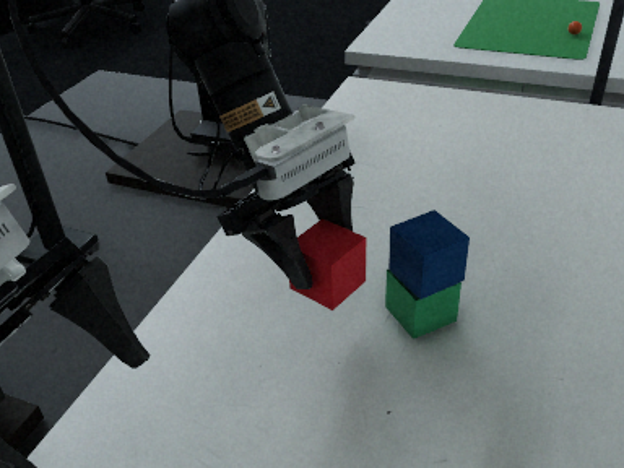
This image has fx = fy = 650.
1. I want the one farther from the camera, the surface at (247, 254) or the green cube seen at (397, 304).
surface at (247, 254)
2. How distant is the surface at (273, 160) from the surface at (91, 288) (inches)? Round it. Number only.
6
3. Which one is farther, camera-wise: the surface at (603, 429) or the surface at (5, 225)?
surface at (603, 429)
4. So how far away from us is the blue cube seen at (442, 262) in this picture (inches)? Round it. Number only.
22
